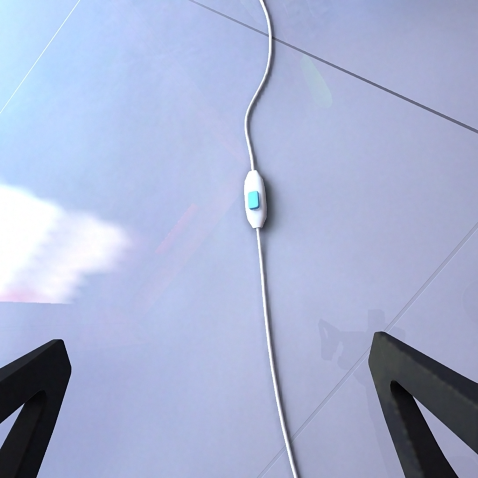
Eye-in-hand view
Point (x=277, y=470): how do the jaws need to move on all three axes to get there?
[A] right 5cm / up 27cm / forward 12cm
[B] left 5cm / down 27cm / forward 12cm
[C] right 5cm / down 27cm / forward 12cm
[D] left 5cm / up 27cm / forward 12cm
[C]

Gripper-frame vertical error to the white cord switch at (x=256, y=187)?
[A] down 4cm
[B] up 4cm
[A]

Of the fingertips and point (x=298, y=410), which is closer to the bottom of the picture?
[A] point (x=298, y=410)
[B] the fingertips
[A]

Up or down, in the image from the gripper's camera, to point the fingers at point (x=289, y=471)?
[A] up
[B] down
[B]

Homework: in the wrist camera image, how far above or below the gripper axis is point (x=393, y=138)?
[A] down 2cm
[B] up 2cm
[B]

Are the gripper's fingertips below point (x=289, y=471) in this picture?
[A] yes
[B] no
[B]

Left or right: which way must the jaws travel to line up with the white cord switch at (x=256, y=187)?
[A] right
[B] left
[A]

